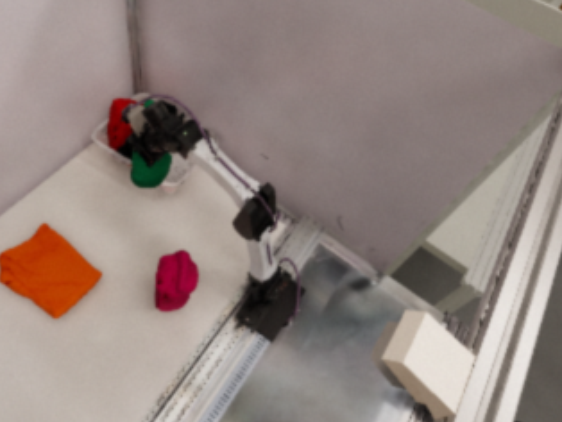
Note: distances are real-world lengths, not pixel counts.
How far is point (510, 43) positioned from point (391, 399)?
98.7 cm

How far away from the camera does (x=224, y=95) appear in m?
1.382

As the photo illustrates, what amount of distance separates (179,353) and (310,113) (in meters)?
0.734

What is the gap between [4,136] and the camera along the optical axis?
1223mm

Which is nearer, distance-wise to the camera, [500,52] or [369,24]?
[500,52]

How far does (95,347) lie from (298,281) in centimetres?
57.5

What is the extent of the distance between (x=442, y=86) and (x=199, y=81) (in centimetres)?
75.6

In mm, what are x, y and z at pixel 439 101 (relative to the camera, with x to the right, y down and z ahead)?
(337, -238, 980)

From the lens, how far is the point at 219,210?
61.19 inches

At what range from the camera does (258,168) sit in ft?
5.164

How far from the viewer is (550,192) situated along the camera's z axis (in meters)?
0.521

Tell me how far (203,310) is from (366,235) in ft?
1.764

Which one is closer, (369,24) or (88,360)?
(369,24)

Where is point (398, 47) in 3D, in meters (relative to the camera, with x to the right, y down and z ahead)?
(0.245, -0.342, 0.933)

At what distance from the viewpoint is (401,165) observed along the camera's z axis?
1186 mm

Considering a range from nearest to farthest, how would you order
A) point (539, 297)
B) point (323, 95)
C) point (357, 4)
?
point (539, 297) → point (357, 4) → point (323, 95)

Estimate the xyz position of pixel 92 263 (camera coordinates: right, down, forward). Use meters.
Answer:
(-0.553, 0.144, 1.398)

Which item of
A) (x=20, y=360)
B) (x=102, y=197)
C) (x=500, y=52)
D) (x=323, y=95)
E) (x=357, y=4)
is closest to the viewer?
(x=500, y=52)

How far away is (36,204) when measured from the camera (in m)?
1.444

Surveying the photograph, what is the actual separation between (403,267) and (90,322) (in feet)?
5.239

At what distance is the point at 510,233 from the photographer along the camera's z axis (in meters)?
0.519

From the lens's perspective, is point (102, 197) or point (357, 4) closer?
point (357, 4)

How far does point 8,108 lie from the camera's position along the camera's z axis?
116.4 cm
